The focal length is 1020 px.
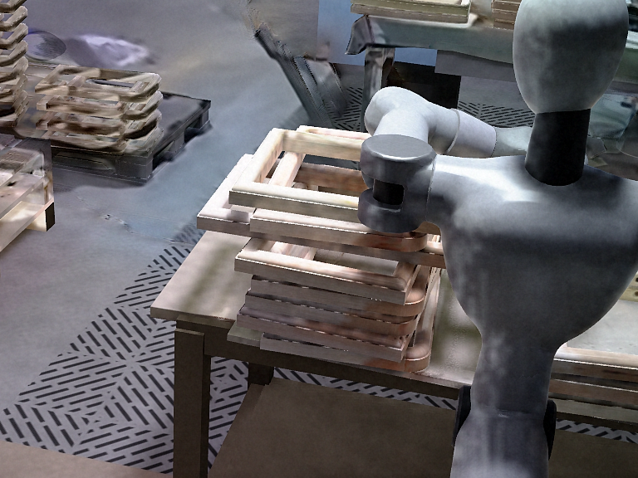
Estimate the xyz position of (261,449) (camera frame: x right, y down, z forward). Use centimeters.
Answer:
(-14.6, 53.2, 258.0)

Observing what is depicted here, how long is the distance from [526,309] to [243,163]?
83.1 cm

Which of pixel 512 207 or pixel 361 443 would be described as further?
pixel 361 443

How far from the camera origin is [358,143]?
6.725ft

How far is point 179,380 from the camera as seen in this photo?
6.837 feet

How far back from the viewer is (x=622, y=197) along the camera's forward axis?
1417 millimetres

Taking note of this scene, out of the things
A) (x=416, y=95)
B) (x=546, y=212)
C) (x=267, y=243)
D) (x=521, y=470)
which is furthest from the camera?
(x=267, y=243)

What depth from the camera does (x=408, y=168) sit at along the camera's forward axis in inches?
57.25

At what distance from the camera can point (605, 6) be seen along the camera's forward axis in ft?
4.35

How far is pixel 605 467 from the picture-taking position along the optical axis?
8.600ft

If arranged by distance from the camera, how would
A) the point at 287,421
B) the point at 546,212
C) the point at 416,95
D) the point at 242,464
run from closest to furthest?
the point at 546,212 → the point at 416,95 → the point at 242,464 → the point at 287,421

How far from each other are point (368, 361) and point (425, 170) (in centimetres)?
54.5

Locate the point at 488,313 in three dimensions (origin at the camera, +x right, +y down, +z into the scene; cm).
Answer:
(24.7, 10.9, 150.0)

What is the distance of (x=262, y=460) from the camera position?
254.2 cm

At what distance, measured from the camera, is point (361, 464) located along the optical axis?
8.392 feet

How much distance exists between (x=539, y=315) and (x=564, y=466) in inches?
50.06

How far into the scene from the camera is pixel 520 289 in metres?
1.44

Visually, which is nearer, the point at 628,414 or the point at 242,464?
the point at 628,414

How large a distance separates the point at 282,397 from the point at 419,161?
4.778ft

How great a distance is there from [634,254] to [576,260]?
86mm

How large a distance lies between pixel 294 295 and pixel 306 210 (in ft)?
0.54

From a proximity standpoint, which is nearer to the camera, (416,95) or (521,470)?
(521,470)

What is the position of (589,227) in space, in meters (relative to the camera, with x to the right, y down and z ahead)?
(0.364, -0.015, 1.386)
